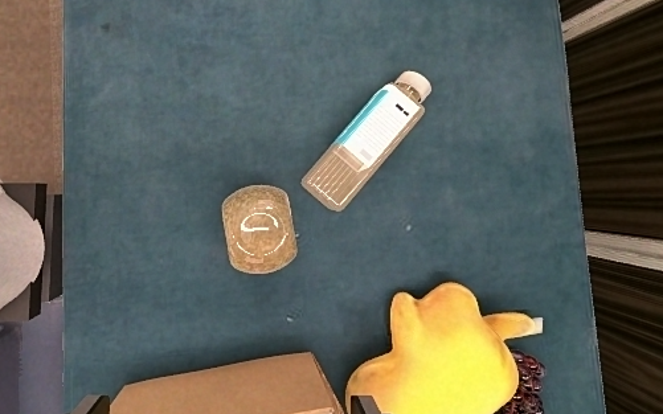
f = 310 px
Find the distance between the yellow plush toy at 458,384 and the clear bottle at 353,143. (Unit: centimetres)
Roughly 27.3 cm.

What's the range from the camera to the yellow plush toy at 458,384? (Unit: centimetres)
The depth is 38.8 cm.

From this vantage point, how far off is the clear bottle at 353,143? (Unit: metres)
It's about 0.385 m away.

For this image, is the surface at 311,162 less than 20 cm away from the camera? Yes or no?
no

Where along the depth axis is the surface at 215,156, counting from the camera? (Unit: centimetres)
39.6 cm from the camera.

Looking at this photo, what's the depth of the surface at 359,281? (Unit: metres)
Roughly 0.454 m from the viewpoint.

